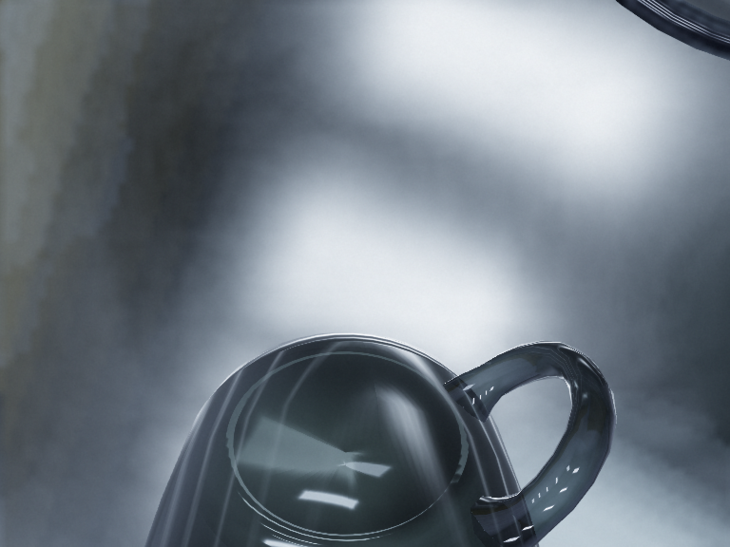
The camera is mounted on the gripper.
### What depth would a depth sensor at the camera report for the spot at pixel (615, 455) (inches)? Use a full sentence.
From the lens, the spot at pixel (615, 455) is about 5 inches away.

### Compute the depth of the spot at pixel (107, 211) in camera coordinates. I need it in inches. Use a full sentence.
The estimated depth of the spot at pixel (107, 211) from the camera is 4 inches.

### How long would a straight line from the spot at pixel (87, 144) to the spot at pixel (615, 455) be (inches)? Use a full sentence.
The distance of the spot at pixel (87, 144) from the spot at pixel (615, 455) is about 4 inches.

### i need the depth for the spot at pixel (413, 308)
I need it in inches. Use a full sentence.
The spot at pixel (413, 308) has a depth from the camera of 5 inches.

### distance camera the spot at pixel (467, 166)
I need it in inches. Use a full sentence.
The spot at pixel (467, 166) appears at a camera distance of 4 inches.

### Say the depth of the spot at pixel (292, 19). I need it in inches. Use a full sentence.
From where the picture was taken, the spot at pixel (292, 19) is about 4 inches away.

